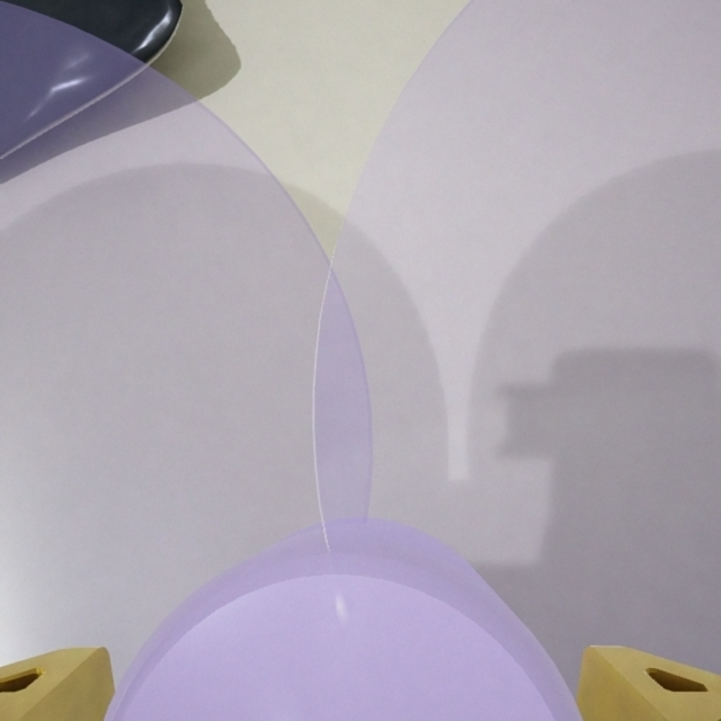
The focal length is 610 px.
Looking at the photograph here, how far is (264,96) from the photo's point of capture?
0.735 ft

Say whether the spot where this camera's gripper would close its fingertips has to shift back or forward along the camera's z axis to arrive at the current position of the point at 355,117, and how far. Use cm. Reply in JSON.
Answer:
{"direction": "forward", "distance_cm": 13.4}

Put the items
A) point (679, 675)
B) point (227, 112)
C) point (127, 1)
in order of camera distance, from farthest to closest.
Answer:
point (227, 112), point (127, 1), point (679, 675)

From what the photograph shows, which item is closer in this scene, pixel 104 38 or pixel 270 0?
pixel 104 38

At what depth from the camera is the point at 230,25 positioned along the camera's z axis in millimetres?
232

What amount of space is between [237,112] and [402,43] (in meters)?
0.068

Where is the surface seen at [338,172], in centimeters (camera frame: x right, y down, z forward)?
(-0.8, -6.6, 21.6)

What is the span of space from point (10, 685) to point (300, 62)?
0.706 ft

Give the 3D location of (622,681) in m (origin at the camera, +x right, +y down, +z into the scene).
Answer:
(0.032, 0.040, 0.076)

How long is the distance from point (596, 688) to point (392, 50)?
0.218 meters

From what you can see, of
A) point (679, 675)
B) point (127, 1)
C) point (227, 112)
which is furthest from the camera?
point (227, 112)

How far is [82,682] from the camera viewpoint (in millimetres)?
80

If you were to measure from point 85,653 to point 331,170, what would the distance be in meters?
0.173

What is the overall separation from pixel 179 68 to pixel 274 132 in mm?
45

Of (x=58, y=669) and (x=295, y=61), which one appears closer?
(x=58, y=669)

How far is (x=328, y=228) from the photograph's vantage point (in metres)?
0.211

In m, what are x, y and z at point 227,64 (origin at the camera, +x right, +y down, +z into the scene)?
(-0.050, -0.110, 0.227)

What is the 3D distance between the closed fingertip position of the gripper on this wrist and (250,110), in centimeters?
19.5

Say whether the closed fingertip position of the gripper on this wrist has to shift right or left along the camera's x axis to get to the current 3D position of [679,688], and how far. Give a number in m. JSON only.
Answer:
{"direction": "right", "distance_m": 0.042}

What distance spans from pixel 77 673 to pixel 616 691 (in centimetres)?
6.9

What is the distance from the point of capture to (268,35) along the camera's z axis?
0.757 feet

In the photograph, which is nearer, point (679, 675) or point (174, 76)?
point (679, 675)

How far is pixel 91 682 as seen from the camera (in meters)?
0.082

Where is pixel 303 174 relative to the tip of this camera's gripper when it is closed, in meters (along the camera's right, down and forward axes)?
(-0.018, -0.111, 0.128)

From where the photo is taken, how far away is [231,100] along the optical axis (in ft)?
0.733

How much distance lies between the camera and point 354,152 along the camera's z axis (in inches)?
8.60

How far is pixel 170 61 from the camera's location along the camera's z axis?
0.747 ft
